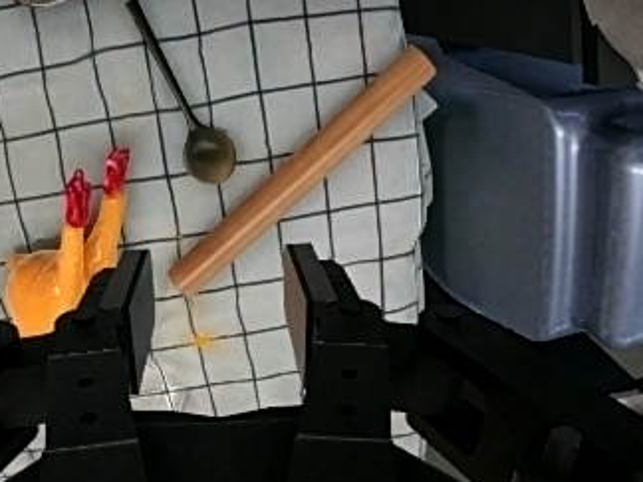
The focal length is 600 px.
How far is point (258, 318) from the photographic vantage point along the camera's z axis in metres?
0.463

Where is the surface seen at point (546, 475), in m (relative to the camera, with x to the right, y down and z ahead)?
(0.034, 0.035, 0.081)

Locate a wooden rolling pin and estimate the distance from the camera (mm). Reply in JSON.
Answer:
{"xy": [213, 250], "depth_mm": 409}

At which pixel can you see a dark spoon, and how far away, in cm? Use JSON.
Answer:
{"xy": [213, 161], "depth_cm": 40.3}

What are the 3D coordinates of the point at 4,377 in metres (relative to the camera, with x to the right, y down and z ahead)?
(-0.058, 0.027, 0.099)

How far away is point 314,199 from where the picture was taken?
0.435 m

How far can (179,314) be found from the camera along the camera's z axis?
1.466ft

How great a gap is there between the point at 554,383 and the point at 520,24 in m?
0.489

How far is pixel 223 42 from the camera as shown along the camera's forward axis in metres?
0.378

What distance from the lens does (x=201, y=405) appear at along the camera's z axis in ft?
1.588

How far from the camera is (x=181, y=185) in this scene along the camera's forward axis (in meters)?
0.409

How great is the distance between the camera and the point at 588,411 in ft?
0.280

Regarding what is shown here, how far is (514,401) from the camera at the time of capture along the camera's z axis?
9.2 centimetres
